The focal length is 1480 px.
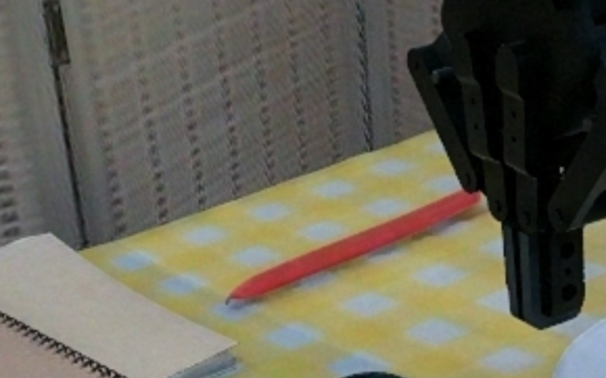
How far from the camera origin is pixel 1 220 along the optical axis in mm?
1045

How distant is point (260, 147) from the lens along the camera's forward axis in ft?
4.373

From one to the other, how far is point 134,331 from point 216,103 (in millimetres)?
466

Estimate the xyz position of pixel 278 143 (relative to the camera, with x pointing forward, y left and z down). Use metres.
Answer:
(1.367, 0.022, -0.042)

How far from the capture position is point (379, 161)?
107.4 cm

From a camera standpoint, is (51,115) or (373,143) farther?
(373,143)

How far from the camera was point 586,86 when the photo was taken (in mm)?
475

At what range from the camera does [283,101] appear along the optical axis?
136.9cm

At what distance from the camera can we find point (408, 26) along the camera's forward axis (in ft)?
4.944

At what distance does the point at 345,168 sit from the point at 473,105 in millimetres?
555

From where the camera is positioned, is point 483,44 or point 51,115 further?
point 51,115

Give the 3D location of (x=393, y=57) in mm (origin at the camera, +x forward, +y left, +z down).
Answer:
(1513, -92, -133)

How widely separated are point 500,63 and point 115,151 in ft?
2.127

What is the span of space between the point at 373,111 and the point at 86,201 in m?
0.491

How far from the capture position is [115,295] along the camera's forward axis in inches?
33.80

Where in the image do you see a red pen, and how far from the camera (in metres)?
(366, 241), 0.904 metres

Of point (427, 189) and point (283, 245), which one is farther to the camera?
point (427, 189)

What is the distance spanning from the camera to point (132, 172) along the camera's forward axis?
1128 mm
